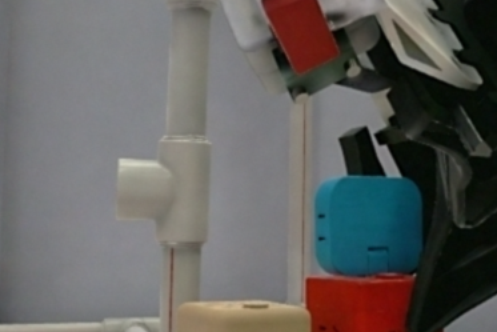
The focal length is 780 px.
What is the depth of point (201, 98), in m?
0.485
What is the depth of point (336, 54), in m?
0.218
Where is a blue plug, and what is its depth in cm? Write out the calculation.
Pixel: (387, 235)
Edge pixels: (368, 176), (368, 276)
Apparent size = 276 − 176 = 100 px
Physical size ≈ 5.7 cm
Depth = focal length × physical size ÷ apparent size = 780 × 5.7 ÷ 100 = 44.5 cm
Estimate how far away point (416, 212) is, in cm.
45.8
